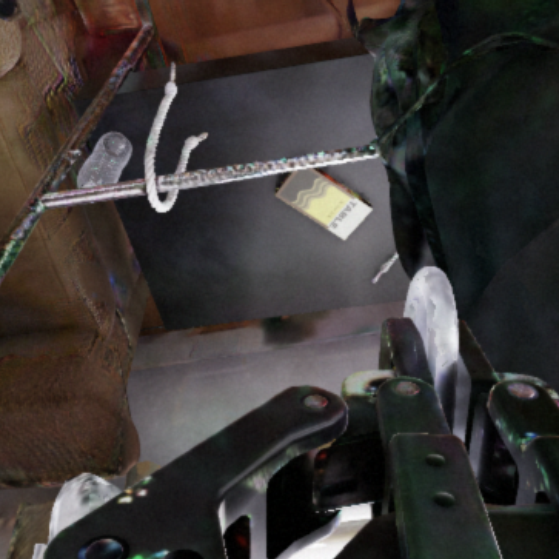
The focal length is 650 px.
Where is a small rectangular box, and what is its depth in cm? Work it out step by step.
Position in the image: (317, 199)
Edges: (287, 175), (360, 222)
Apparent span = sqrt((360 - 287)**2 + (222 - 175)**2) = 87 px
Actual span ~ 17.9 cm
Distance from the camera = focal length * actual span / apparent span = 650 * 17.9 / 87 = 133.7 cm
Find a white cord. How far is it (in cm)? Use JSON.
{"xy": [150, 168], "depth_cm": 81.7}
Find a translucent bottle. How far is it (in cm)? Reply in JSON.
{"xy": [108, 160], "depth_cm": 113.6}
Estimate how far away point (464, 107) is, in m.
0.712
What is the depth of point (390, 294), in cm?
147.7
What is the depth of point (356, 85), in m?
1.173
